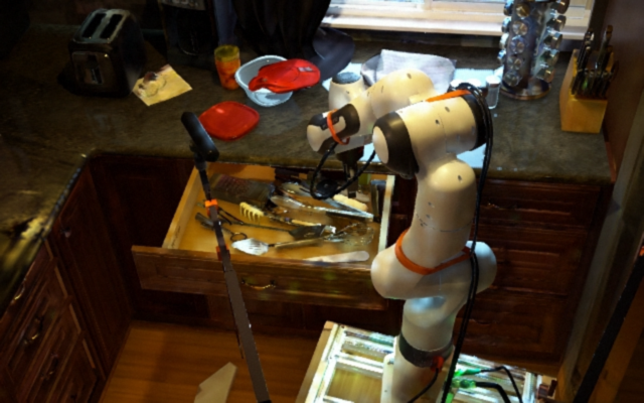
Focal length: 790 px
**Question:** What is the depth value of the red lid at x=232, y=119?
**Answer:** 234 cm.

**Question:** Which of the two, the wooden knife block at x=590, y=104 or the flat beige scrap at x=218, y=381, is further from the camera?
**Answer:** The flat beige scrap is the farther one.

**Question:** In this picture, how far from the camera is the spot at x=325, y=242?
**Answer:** 219 cm from the camera.

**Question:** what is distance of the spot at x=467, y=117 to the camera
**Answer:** Maybe 138 cm.

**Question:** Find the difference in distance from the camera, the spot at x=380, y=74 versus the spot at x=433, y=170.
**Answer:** The gap is 107 cm.

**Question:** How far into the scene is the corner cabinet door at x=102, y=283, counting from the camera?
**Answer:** Roughly 256 cm from the viewpoint.

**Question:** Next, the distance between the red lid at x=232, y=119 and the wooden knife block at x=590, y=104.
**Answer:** Estimated: 102 cm.

